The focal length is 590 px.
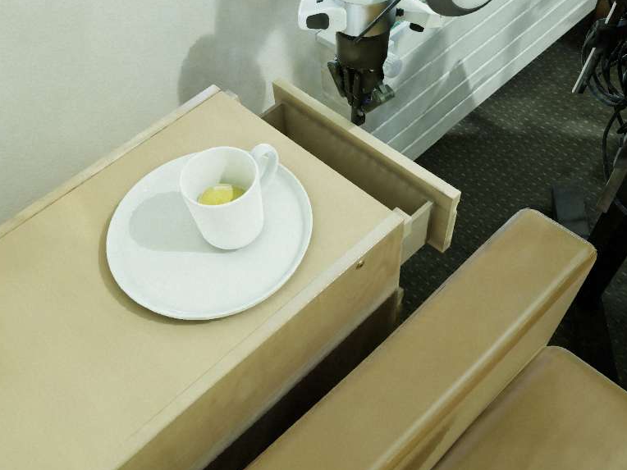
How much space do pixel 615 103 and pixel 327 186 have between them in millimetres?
599

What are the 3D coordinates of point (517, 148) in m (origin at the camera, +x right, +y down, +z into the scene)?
(0.593, -0.251, 1.762)

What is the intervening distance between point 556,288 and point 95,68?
2.331 ft

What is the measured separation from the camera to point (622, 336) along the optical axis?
141.0cm

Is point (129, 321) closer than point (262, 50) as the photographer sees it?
Yes

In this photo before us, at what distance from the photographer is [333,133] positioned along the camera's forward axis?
3.167 feet

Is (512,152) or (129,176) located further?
(512,152)

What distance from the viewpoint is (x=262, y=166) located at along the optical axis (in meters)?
0.807

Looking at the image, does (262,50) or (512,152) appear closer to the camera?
(262,50)

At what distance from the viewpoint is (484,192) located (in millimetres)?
1680

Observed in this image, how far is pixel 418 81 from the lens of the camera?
1339mm

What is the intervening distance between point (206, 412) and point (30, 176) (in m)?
0.492

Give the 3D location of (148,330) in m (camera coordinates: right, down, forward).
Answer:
(-0.193, 0.112, 0.682)

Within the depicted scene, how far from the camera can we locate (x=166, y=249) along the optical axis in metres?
0.740

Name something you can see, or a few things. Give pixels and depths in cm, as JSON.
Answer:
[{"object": "white mug", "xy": [234, 217], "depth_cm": 66.8}]

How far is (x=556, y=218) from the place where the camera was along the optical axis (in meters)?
1.542

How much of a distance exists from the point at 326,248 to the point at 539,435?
421 mm

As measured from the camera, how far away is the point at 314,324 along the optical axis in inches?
29.03
